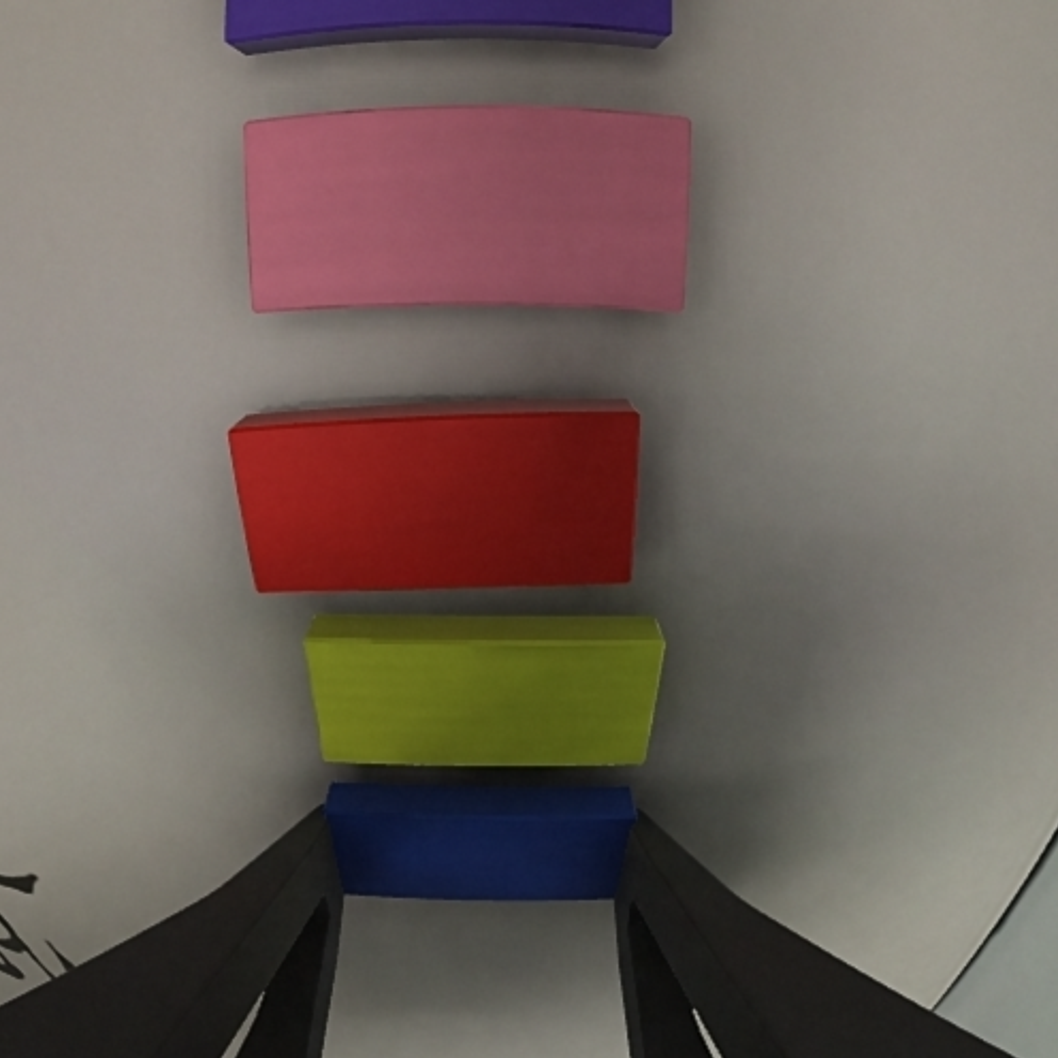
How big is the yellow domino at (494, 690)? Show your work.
Physical size ≈ 4.4 cm
Edges: (311, 690), (656, 690)
Size in pixels = 656 − 311 = 345 px
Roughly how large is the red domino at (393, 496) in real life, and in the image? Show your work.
Physical size ≈ 4.4 cm
Edges: (239, 501), (637, 490)
Size in pixels = √((637 − 239)² + (501 − 490)²) = 398 px
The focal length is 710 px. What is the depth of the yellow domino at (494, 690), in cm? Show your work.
Depth = focal length × physical size / size in pixels = 710 × 4.4 / 345 = 9.1 cm
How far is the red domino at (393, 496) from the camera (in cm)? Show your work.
Depth = focal length × physical size / size in pixels = 710 × 4.4 / 398 = 7.8 cm
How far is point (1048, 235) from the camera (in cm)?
6.4
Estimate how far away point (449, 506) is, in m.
0.077
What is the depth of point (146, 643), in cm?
9.5
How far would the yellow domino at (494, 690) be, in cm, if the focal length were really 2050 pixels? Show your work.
Depth = focal length × physical size / size in pixels = 2050 × 4.4 / 345 = 26.1 cm
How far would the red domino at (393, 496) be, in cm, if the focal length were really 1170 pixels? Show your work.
Depth = focal length × physical size / size in pixels = 1170 × 4.4 / 398 = 12.9 cm
